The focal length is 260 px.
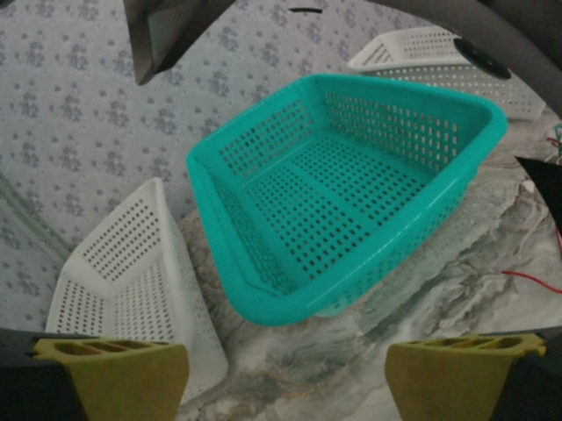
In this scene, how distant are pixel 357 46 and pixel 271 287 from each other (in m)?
0.574

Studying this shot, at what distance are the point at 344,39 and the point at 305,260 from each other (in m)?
0.499

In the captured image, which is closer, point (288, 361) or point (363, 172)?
point (288, 361)

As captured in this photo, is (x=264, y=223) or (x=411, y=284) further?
(x=264, y=223)

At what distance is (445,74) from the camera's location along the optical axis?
0.865ft

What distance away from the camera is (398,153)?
0.998ft

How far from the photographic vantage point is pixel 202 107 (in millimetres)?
414

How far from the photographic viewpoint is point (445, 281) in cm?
18.5

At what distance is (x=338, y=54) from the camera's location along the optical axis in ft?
1.605

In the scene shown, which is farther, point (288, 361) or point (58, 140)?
point (58, 140)

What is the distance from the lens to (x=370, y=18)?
18.91 inches

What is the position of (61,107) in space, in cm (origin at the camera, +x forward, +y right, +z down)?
(28.7, -36.0, -16.9)

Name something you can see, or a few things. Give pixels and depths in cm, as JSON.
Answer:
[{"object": "white basket", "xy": [188, 303], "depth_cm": 15.7}, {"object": "teal basket", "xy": [392, 240], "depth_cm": 12.3}]

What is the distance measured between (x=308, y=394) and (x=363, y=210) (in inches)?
7.85

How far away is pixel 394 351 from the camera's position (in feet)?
0.244

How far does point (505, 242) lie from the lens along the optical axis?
6.85 inches

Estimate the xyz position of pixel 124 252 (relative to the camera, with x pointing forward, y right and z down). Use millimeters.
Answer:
(388, -274, 73)

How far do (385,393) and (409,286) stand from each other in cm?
9.5
